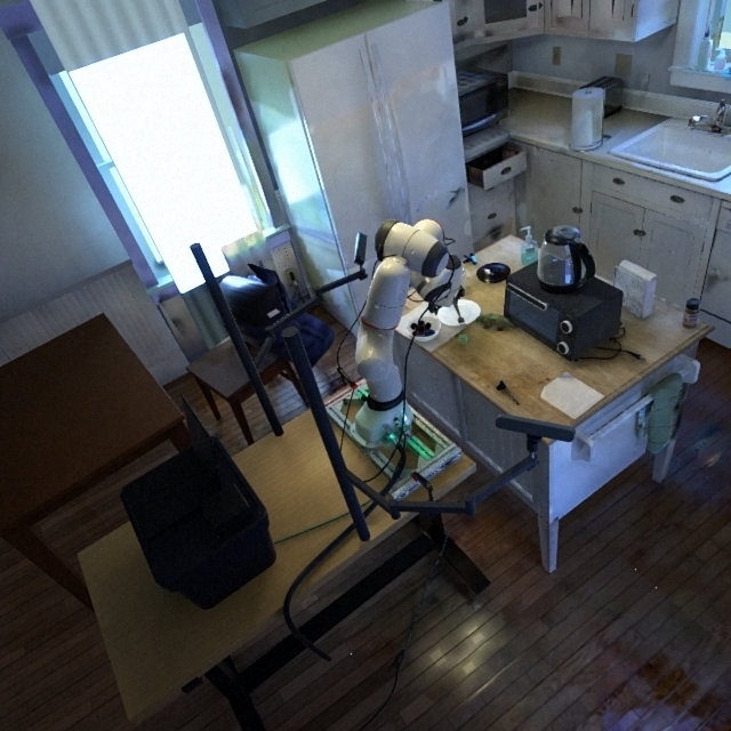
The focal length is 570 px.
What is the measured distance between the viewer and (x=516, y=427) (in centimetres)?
129.5

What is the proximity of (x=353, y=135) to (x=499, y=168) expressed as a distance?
1010 mm

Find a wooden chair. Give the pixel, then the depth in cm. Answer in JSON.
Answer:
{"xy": [222, 370], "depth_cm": 313.4}

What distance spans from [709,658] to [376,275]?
1841 mm

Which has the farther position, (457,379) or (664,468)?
(664,468)

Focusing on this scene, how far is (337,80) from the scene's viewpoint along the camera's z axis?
2.767m

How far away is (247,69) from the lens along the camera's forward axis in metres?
3.077

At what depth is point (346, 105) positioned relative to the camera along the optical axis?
285.3 centimetres

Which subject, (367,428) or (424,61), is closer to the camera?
(367,428)

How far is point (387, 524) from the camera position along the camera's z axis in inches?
67.73

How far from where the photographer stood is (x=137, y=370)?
279.7 centimetres

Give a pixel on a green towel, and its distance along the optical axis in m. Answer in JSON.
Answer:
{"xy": [658, 419], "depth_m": 1.987}

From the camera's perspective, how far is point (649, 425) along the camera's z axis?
2024 mm

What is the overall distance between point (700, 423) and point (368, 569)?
176.9cm

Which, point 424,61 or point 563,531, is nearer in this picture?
point 563,531

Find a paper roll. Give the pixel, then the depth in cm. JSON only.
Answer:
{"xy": [589, 111], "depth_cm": 305.2}

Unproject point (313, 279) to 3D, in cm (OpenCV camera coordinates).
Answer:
(-36.6, -60.7, 399.4)

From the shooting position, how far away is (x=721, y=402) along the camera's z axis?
2852mm

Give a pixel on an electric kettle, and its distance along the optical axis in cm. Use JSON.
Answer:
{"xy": [561, 242], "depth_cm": 186.1}

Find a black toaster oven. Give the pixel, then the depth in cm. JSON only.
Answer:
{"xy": [563, 320], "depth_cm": 193.0}

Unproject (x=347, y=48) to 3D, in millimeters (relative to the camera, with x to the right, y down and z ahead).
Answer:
(-85, -1519, 2718)

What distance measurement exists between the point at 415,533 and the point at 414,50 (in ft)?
7.905

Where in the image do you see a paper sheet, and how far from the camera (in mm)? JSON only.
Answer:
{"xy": [581, 394], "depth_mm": 1881}
